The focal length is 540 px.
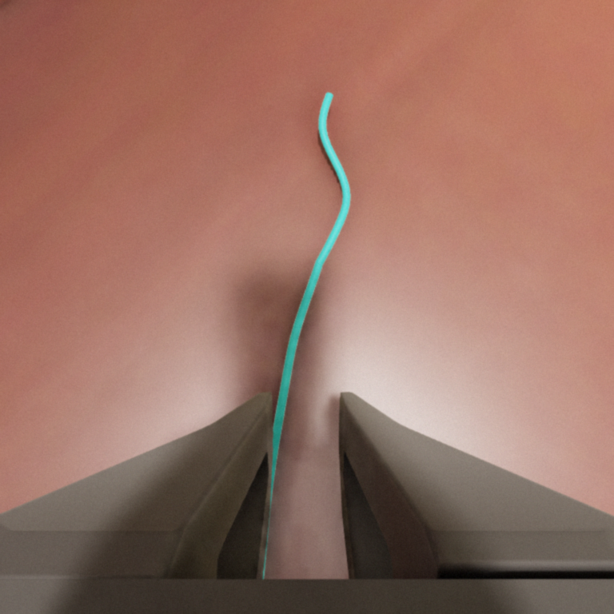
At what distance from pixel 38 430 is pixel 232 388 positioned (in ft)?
0.169

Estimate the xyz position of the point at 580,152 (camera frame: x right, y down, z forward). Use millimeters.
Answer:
(83, -47, 165)

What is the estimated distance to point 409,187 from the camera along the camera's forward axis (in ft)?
0.531

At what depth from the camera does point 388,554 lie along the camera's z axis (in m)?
0.098

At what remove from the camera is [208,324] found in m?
0.150

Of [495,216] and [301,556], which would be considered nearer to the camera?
[301,556]

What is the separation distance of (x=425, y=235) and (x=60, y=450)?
116 mm

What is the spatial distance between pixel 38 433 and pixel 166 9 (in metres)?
0.138

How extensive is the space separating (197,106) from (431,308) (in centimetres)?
9.5

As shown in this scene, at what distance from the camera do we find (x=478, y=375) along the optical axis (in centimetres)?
14.7

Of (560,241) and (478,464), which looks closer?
(478,464)

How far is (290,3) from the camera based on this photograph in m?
0.180

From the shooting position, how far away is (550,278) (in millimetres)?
154

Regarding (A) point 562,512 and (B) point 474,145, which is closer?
(A) point 562,512

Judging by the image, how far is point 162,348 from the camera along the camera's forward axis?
148mm

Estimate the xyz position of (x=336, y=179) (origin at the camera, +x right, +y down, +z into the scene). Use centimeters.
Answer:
(0.9, -3.8, 16.2)

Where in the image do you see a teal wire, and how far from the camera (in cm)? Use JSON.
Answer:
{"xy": [296, 328], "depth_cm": 14.7}

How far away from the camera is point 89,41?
17.5 centimetres
